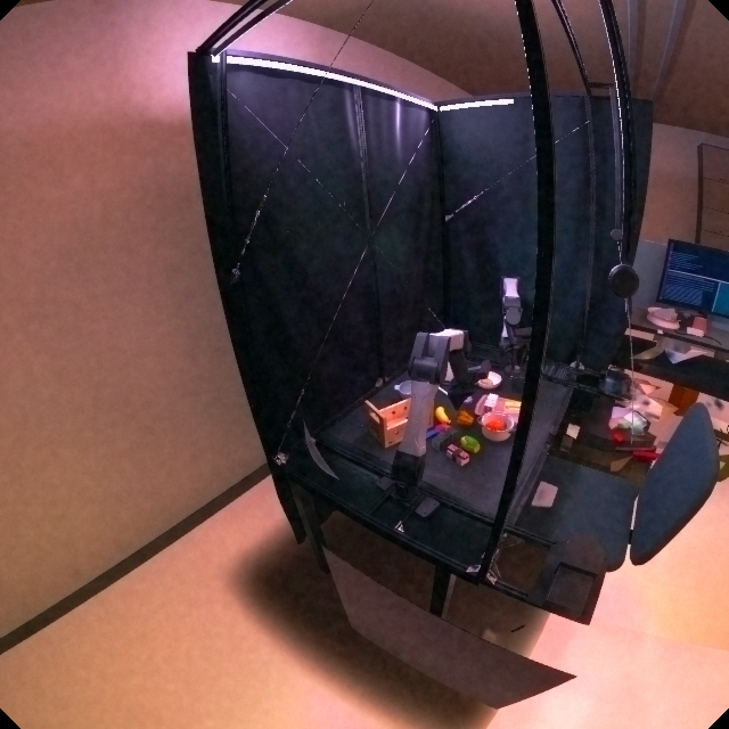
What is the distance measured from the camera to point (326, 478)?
1.051 meters

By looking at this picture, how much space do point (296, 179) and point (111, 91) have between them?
104.8 cm

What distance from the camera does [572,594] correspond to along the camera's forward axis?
0.533 meters

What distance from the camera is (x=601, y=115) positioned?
0.933m

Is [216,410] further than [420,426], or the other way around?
[216,410]

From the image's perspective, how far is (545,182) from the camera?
311 millimetres

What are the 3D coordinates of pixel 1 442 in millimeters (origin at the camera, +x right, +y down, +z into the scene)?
(-1509, 325, 836)

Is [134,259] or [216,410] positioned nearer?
[134,259]

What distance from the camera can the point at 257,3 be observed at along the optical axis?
0.400 meters

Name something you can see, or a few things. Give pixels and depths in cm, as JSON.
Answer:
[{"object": "white pot", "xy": [488, 434], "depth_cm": 111.8}]

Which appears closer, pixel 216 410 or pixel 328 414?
pixel 328 414

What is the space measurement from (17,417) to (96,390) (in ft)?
1.328

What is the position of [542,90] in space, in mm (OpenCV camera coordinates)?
(192, -295, 254)

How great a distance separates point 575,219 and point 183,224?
1.748m

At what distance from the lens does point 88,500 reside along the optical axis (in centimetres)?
119.5

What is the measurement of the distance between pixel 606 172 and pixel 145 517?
2759 mm

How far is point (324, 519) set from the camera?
1.448 m

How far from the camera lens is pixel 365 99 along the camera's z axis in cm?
105.1
